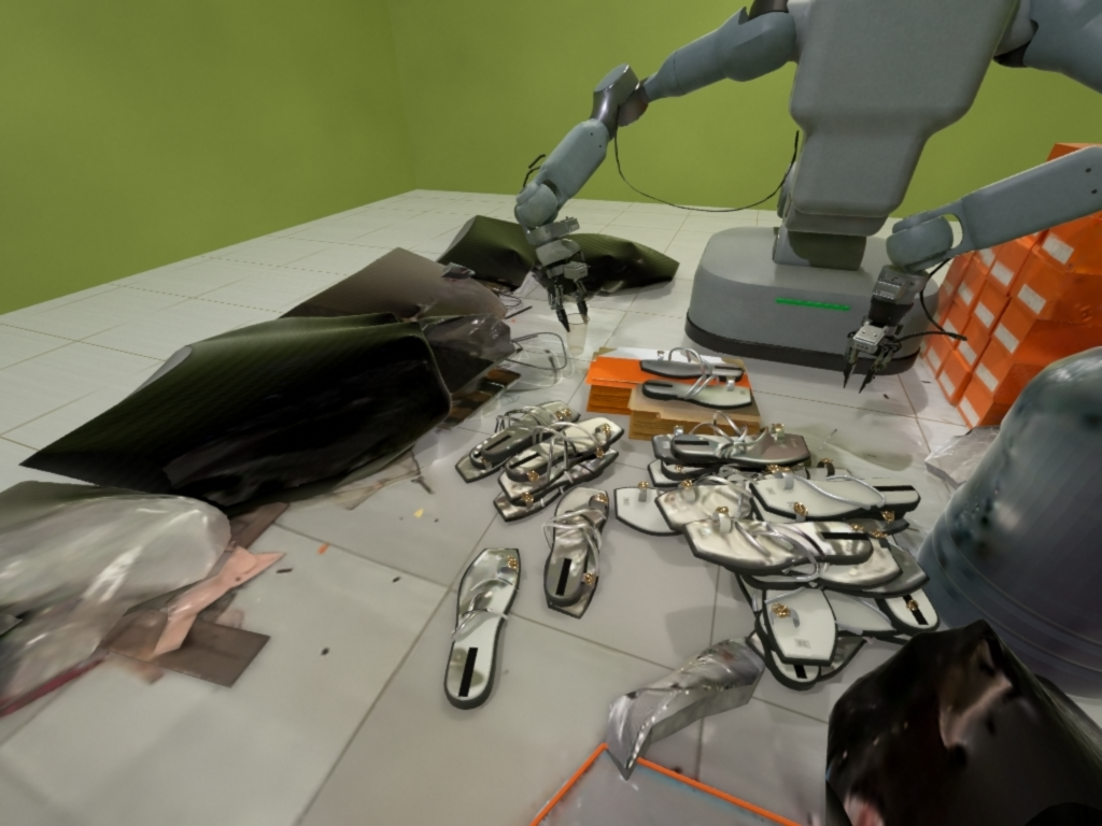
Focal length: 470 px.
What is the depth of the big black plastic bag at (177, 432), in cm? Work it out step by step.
Physical size ≈ 92.0 cm
Opposite edges: (22, 466), (441, 376)
Size in pixels = sqrt((441 - 22)^2 + (466 - 376)^2) = 429 px
Depth = focal length * physical size / size in pixels = 470 * 92.0 / 429 = 100.8 cm
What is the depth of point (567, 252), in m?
1.114
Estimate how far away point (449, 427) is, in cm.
108.2
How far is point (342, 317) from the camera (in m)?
1.299
